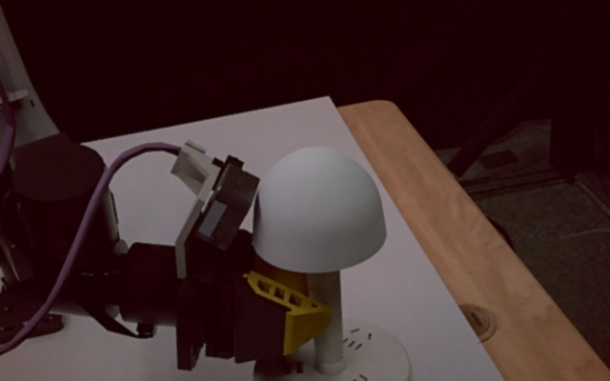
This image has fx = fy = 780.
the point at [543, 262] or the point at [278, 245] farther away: the point at [543, 262]
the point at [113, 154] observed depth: 1.121 m
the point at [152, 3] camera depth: 1.983 m
